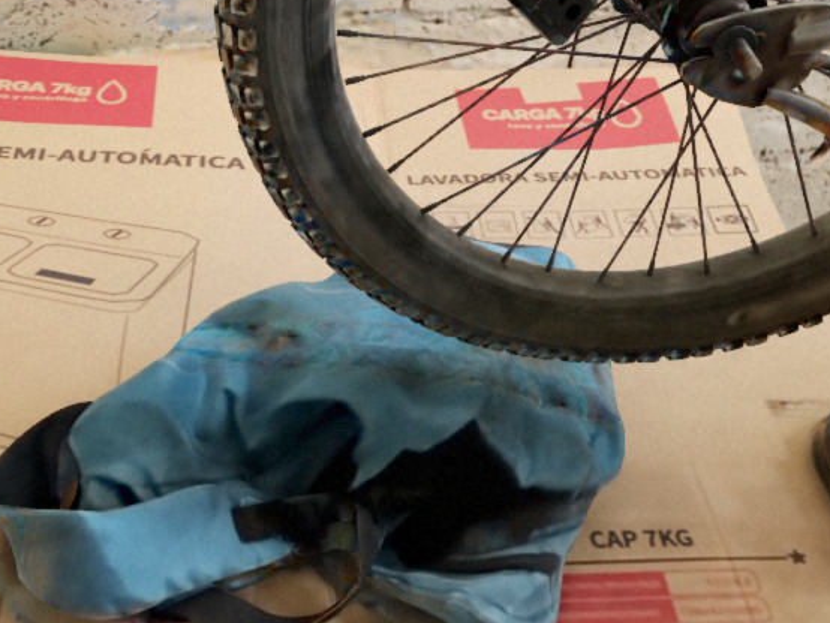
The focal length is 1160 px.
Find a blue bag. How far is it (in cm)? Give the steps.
Location: (271, 384)
Opposite edges: (22, 434), (610, 483)
Span in the image = √((610 - 22)² + (483 - 434)²) = 590 px
Physical span ≈ 43.0 cm
Depth = focal length · physical span / span in the image = 1160 · 43.0 / 590 = 84.5 cm
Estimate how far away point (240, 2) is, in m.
0.59
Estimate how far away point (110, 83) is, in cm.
131.9
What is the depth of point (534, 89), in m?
1.34
